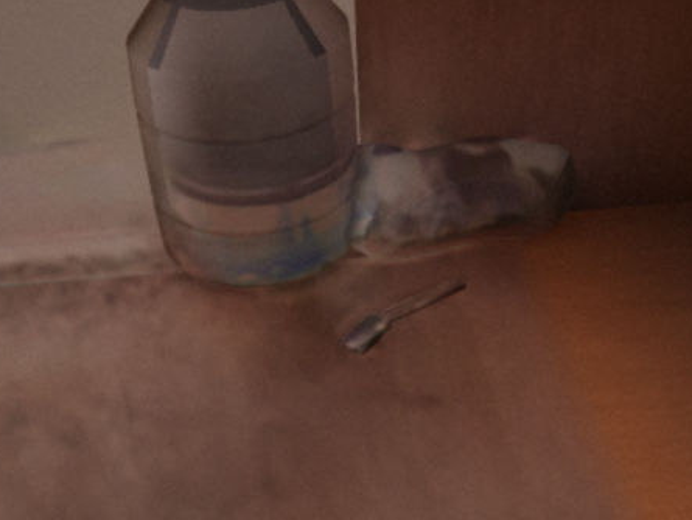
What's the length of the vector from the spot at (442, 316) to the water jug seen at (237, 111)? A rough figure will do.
32 cm
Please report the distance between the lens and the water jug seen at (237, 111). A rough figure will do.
102 cm
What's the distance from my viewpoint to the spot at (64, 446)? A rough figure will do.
97 cm
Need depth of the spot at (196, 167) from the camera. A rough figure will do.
107 cm
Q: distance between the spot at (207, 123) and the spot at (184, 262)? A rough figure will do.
21 cm
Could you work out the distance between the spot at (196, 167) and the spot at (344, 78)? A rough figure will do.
19 cm
